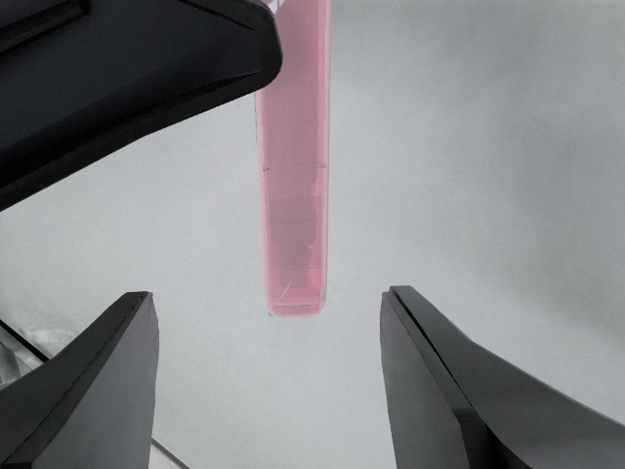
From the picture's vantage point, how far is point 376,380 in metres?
0.358

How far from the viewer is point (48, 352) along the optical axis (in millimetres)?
564

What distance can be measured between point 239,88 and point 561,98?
16.0 centimetres

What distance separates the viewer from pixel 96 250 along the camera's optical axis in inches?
19.14

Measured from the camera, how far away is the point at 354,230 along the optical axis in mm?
343

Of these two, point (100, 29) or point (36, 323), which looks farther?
point (36, 323)

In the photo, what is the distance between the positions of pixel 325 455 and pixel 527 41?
0.730 feet

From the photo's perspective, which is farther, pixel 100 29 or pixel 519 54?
pixel 519 54

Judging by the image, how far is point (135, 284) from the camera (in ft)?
1.533

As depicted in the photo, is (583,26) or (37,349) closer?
(583,26)

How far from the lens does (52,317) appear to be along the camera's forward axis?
1.792 feet

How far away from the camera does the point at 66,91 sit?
138mm

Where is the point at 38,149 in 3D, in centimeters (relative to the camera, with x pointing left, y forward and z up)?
(4.9, 14.3, 1.5)

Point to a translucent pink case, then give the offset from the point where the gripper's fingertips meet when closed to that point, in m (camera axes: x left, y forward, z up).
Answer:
(286, 239), offset (-0.003, 0.022, 0.007)

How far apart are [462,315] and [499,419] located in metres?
0.235

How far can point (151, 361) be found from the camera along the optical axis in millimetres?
145

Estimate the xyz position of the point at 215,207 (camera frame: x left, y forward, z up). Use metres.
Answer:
(0.048, 0.401, 0.013)

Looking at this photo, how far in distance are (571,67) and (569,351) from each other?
10.0 cm
